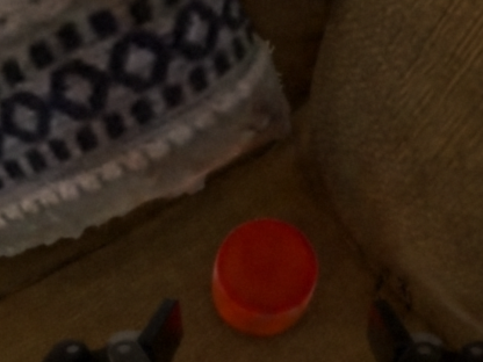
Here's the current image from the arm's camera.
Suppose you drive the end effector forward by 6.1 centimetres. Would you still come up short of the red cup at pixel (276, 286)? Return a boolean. false
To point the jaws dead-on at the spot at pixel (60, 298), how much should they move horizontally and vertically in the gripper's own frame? It's 20.4 centimetres to the left and 6.7 centimetres down.
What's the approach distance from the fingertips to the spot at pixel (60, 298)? Roughly 8.7 centimetres.
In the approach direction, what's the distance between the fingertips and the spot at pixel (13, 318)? Approx. 6.7 centimetres.
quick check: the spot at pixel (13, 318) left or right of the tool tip Left, that's it.
